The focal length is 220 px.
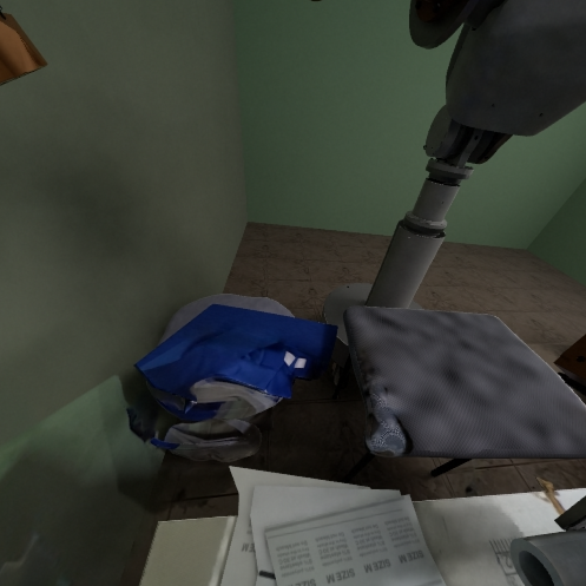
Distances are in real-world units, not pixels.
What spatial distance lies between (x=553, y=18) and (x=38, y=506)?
1.137 m

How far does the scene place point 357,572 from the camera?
0.375 ft

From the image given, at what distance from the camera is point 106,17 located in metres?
0.637

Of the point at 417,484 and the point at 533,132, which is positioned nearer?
the point at 533,132

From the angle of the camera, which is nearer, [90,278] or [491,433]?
[491,433]

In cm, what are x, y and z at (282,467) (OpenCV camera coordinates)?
(-2.9, 68.6, 76.5)

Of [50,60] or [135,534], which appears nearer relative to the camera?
[50,60]

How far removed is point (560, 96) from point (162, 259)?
1.059 metres

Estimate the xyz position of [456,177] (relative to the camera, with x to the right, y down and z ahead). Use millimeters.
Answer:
(459, -295, 624)

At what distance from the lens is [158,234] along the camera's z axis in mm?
818

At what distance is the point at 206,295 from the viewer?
1297 mm

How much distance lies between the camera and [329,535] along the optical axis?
0.423 feet

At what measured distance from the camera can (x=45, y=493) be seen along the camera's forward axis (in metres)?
0.397

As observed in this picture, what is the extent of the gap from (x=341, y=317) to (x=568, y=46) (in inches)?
32.72

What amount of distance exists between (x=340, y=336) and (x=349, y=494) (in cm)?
76.6

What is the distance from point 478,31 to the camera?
0.423 meters

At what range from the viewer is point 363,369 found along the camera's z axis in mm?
462

